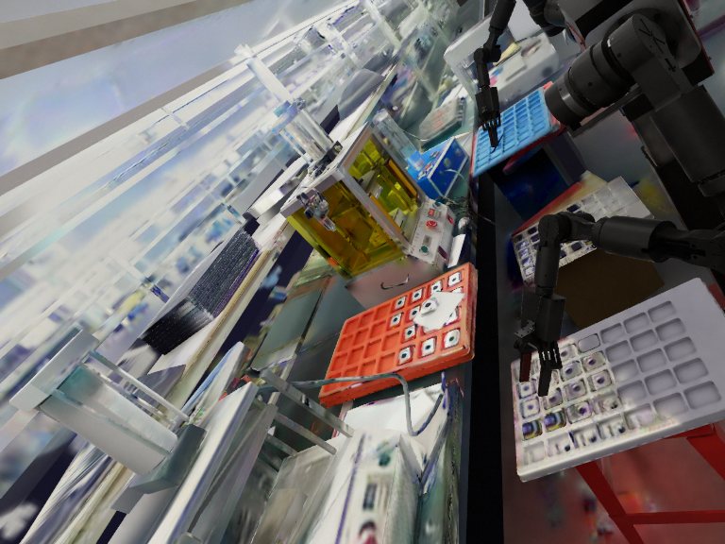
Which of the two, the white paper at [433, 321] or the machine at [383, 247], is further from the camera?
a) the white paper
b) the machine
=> b) the machine
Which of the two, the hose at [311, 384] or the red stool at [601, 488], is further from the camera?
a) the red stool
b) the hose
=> a) the red stool
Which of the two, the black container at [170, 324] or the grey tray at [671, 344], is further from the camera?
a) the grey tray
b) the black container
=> b) the black container
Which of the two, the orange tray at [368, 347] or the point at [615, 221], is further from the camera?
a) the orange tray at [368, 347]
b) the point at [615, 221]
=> a) the orange tray at [368, 347]
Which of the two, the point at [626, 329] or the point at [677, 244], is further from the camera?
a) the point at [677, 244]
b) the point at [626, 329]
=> b) the point at [626, 329]
